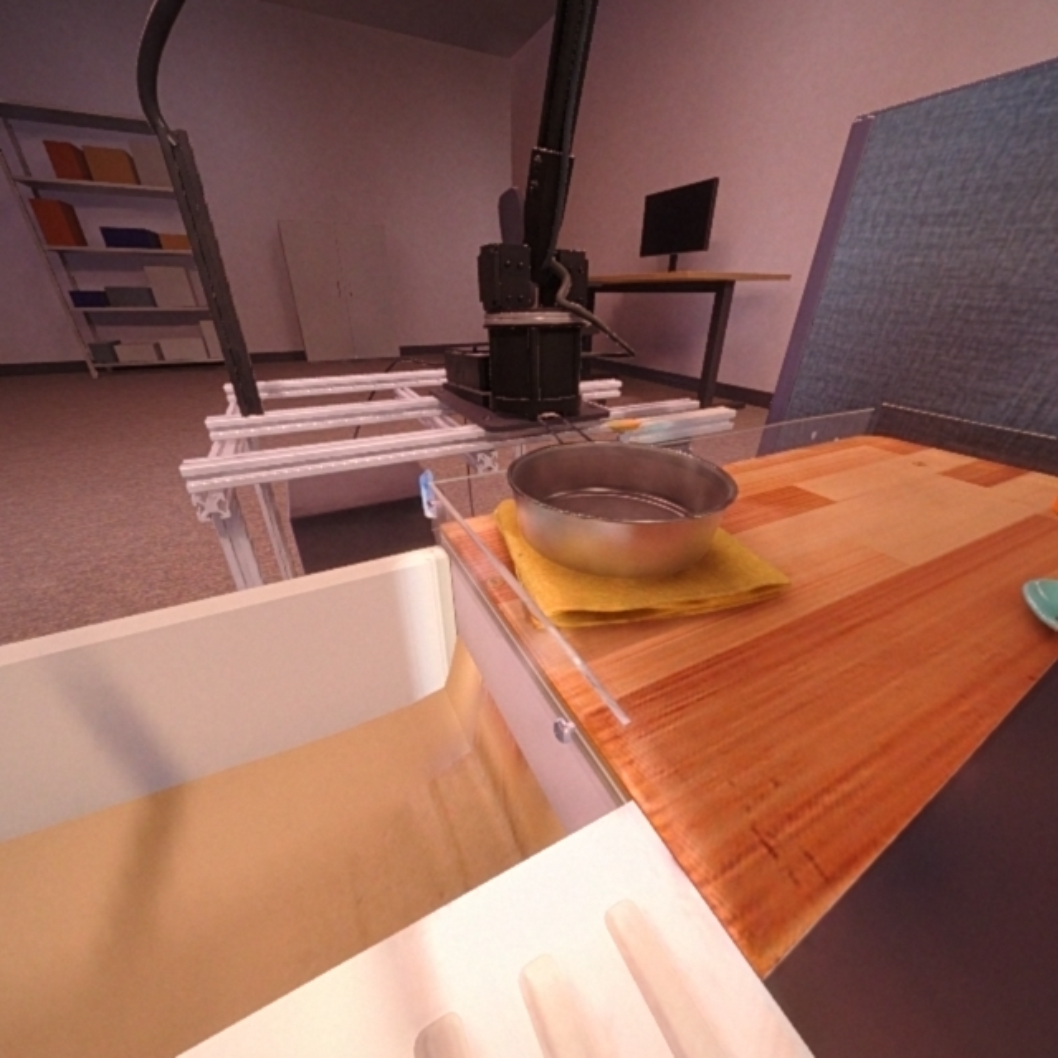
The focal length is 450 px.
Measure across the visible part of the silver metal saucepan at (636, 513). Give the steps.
Real size ≈ 8.7 cm
Endpoints: (506, 475), (713, 536)
Apparent size = √((713 − 506)² + (536 − 475)²) = 216 px
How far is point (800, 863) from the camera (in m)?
0.095
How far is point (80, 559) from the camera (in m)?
1.195
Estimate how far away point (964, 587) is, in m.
0.185
